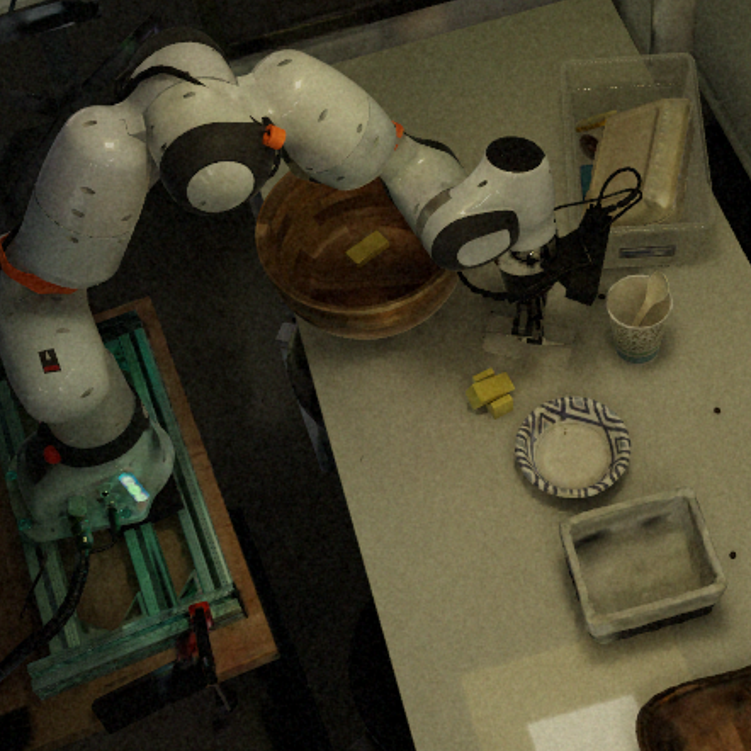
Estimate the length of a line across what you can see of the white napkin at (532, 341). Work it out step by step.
Real span ≈ 13.2 cm
Edge pixels: (480, 331), (572, 349)
Span in pixels = √((572 - 480)² + (349 - 331)²) = 94 px
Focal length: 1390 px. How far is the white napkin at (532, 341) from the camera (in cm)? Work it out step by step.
Distance = focal length × real span / span in pixels = 1390 × 13.2 / 94 = 195.2 cm
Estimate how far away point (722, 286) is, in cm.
200.0
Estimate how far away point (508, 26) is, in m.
2.328
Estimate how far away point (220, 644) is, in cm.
177.7
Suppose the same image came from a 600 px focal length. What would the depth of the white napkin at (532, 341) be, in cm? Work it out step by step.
Distance = focal length × real span / span in pixels = 600 × 13.2 / 94 = 84.3 cm
